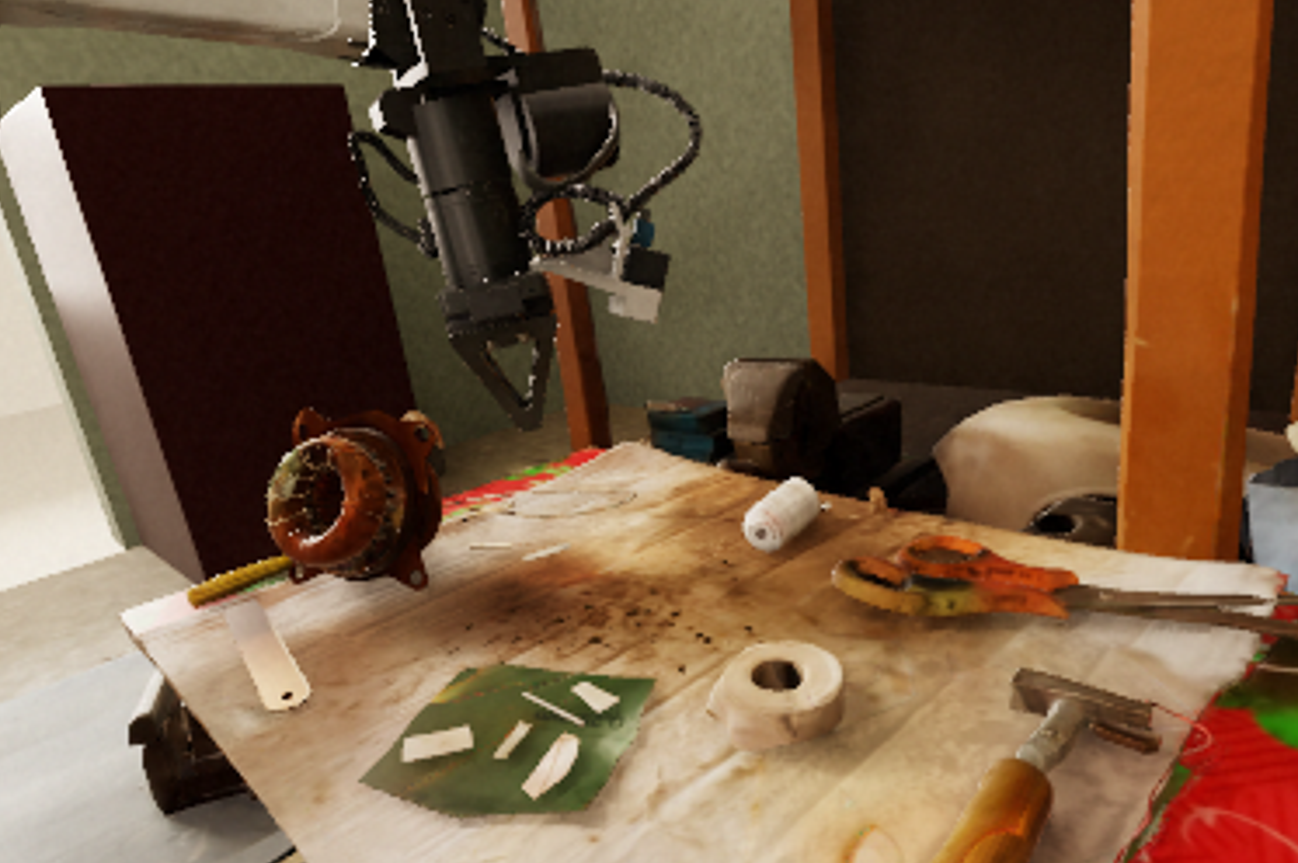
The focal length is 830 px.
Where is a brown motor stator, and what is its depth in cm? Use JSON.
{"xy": [370, 513], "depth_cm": 51.9}
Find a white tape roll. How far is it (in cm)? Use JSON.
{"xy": [777, 711], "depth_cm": 35.4}
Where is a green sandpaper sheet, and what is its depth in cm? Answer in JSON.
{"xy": [457, 784], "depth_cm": 35.5}
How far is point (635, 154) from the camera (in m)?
2.070
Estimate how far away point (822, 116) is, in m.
1.255
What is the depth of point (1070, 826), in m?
0.299
